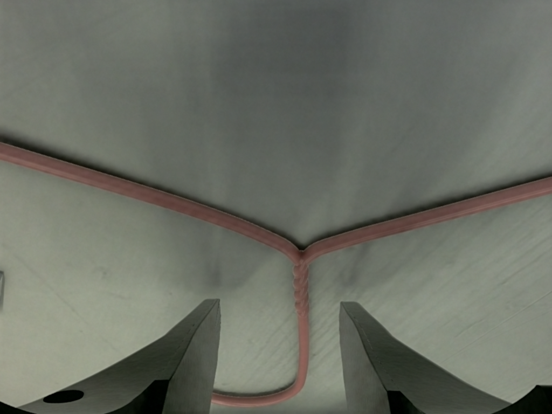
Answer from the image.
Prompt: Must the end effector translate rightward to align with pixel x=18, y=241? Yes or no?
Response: no

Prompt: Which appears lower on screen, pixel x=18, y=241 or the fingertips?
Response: the fingertips

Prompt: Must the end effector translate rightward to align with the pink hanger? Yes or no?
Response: no

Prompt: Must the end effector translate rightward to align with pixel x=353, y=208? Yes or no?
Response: yes

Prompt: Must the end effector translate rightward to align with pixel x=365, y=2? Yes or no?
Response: yes

